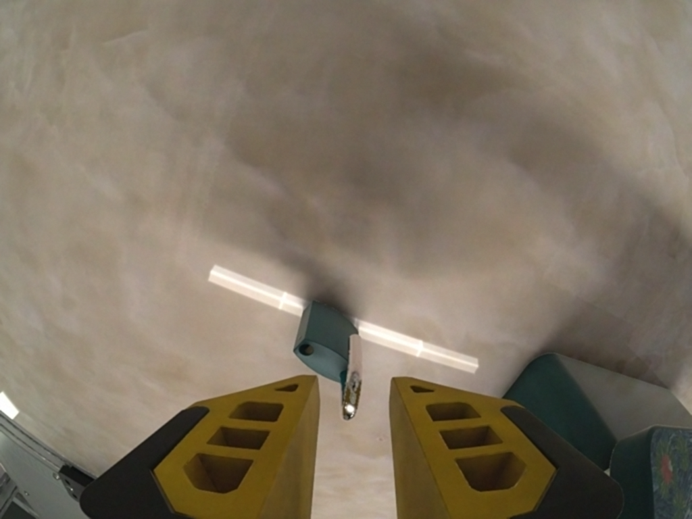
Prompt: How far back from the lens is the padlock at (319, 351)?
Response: Maybe 10.4 centimetres.

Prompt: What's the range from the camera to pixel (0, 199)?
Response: Somewhere near 11.1 centimetres.

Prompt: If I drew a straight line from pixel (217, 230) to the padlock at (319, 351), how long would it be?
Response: Approximately 5.7 centimetres.

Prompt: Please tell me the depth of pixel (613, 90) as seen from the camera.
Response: It's roughly 9.2 centimetres from the lens.

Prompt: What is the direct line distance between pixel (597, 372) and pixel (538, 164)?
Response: My estimate is 11.2 centimetres.

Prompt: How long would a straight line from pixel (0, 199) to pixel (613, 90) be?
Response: My estimate is 29.2 centimetres.

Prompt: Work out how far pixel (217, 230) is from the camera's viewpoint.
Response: That's 11.7 centimetres.

